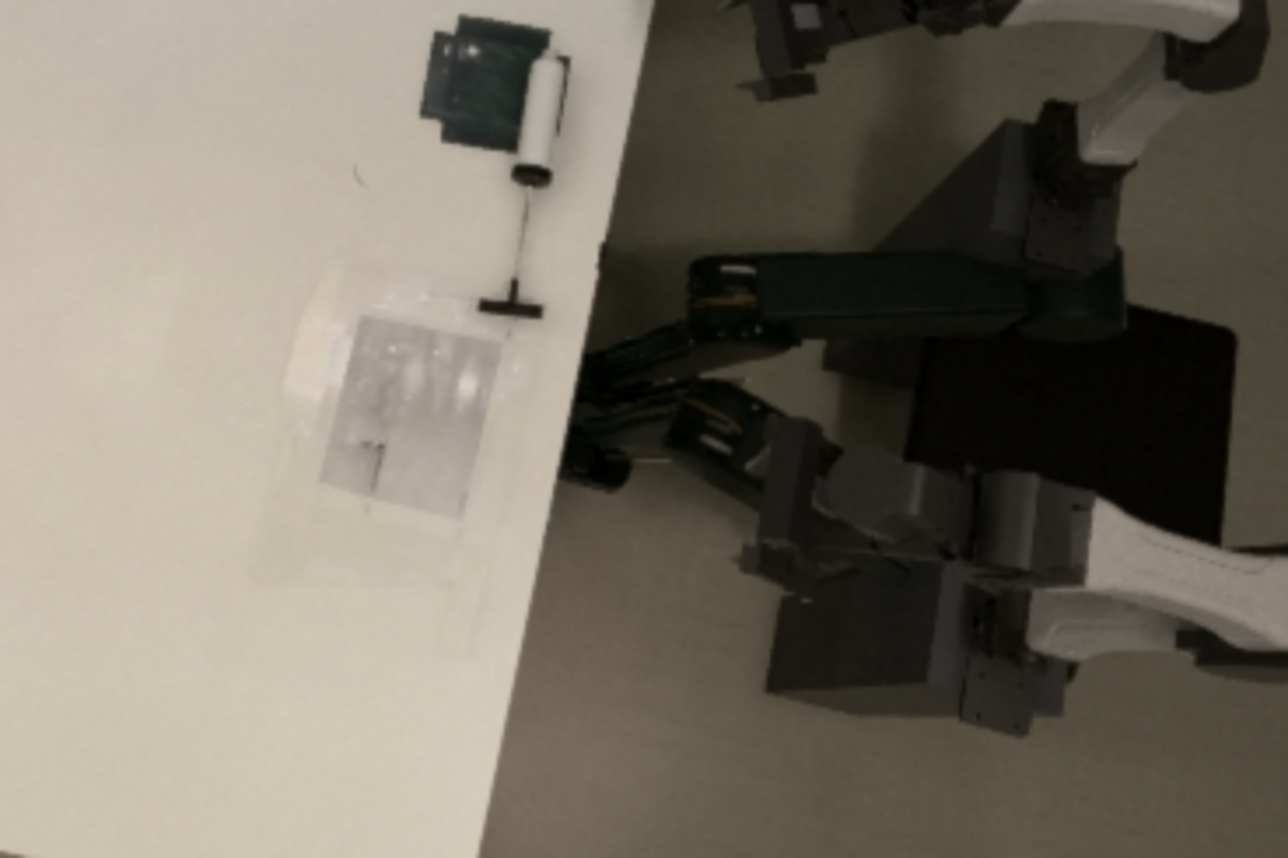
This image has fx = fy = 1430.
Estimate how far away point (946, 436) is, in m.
1.76
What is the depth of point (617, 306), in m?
2.25
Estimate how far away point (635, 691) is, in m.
2.08
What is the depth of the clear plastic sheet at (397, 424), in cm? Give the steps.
Actual span ~ 31.1 cm
Opposite edges: (363, 580), (431, 276)
Apparent span = sqrt((431 - 363)**2 + (580 - 276)**2) = 312 px
Depth = focal length * actual span / apparent span = 1430 * 31.1 / 312 = 142.5 cm
